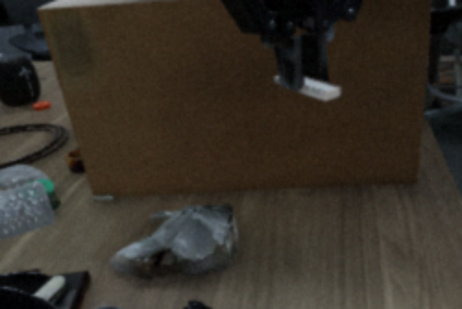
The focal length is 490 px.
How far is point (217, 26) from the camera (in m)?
0.572
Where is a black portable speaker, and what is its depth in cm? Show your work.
Pixel: (17, 86)
Endpoints: (6, 55), (22, 105)
Apparent span = √((22 − 6)² + (105 − 55)²) = 52 px
True span ≈ 10.7 cm
Depth = focal length × true span ÷ apparent span = 490 × 10.7 ÷ 52 = 100.8 cm
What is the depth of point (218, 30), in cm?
57.4
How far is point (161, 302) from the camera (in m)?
0.496
